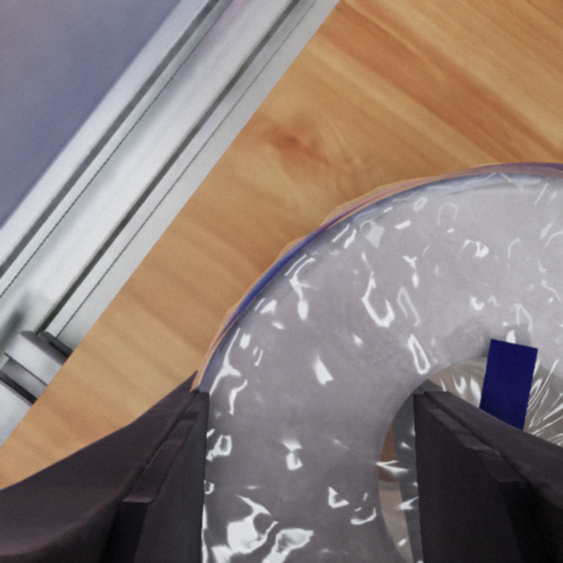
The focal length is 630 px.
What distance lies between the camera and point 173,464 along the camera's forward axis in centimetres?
7.2

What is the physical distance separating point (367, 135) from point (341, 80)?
0.074ft

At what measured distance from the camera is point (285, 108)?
0.760ft

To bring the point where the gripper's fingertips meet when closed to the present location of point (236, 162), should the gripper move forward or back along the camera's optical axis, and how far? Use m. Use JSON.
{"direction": "forward", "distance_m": 0.108}

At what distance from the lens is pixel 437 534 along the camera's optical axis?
0.093 meters

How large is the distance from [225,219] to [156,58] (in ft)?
0.323

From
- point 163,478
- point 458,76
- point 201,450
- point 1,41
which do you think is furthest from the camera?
point 458,76

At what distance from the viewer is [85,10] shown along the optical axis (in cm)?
23.2

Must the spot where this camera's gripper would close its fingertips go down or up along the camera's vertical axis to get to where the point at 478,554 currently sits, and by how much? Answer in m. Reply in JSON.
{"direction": "down", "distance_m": 0.017}

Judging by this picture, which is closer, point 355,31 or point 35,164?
point 355,31

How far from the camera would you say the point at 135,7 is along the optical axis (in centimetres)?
26.0

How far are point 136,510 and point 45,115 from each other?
0.229 metres

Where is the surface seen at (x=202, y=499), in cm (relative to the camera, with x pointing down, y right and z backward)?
(3.5, -1.3, -10.2)

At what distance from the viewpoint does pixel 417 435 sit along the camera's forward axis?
104mm

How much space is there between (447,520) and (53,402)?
0.169 meters

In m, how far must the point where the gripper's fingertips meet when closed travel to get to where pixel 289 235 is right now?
0.110

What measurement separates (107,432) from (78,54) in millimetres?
145

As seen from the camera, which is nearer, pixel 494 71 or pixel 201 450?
pixel 201 450

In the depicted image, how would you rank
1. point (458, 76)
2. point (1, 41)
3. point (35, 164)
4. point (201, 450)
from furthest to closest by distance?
point (35, 164)
point (458, 76)
point (1, 41)
point (201, 450)

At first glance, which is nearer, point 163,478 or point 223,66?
point 163,478

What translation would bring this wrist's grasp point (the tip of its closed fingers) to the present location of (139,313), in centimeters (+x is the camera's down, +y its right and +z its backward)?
(-0.3, -5.5, -10.3)

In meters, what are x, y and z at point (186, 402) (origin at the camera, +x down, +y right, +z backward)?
(0.019, -0.015, -0.098)

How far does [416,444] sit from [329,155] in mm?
145

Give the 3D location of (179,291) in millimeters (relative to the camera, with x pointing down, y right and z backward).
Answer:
(4, -36, -225)

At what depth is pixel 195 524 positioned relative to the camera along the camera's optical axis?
0.094 meters

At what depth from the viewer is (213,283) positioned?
22.6 cm

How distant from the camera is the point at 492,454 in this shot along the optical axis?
0.074 metres
